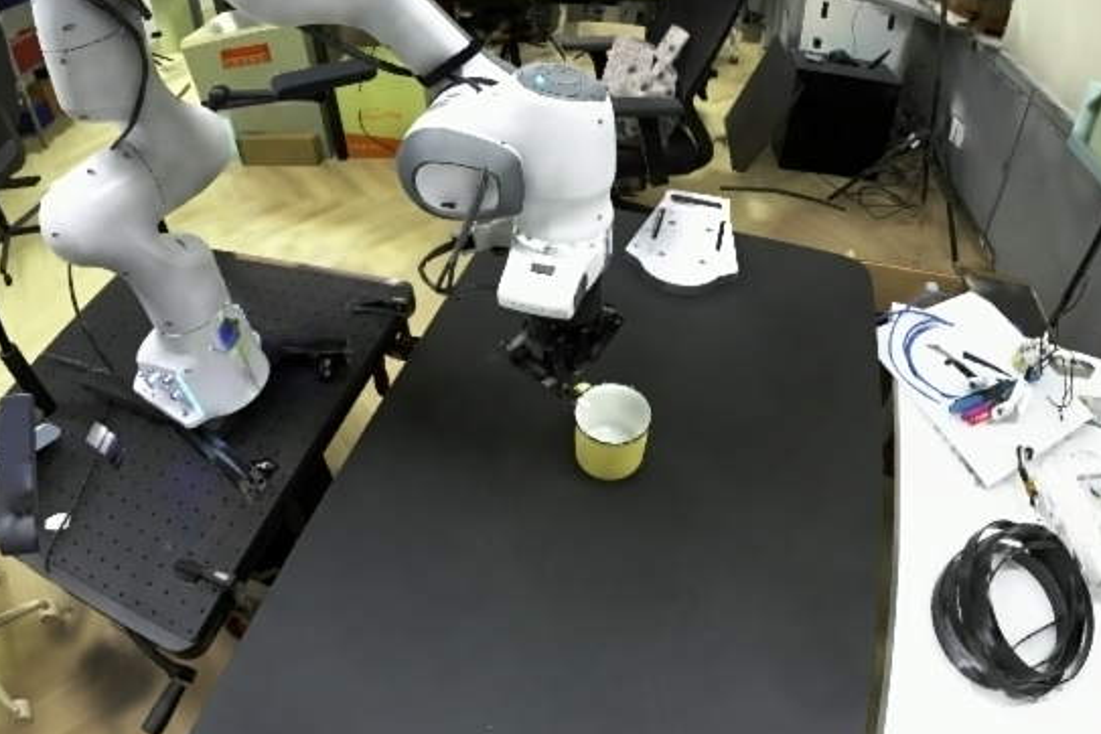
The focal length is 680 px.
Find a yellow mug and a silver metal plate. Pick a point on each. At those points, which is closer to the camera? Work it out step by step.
Yellow mug: at (625, 422), depth ≈ 86.1 cm
Silver metal plate: at (670, 268), depth ≈ 108.3 cm
Compare the depths: 86.1 < 108.3
Answer: yellow mug
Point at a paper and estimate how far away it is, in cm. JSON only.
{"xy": [998, 337], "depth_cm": 97.3}
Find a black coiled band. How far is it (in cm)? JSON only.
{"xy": [986, 625], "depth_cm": 58.6}
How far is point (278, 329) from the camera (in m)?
1.054
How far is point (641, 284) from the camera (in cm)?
108.8
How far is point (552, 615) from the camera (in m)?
0.711
